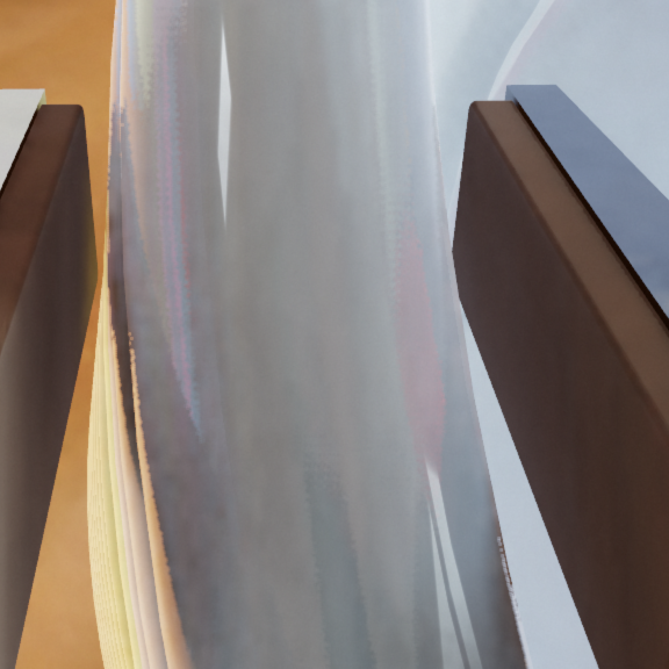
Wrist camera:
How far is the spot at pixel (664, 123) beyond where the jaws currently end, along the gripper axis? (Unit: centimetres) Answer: 11 centimetres
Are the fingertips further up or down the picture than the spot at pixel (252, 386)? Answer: up
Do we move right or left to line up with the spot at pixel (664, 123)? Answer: right
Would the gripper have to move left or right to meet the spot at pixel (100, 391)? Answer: left
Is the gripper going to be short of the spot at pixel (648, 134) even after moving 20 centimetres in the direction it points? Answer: no
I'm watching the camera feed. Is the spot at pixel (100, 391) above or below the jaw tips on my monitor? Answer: below
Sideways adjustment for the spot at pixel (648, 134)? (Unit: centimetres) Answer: 8 centimetres right
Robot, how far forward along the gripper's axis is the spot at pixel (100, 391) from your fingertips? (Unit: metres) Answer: 0.03 metres
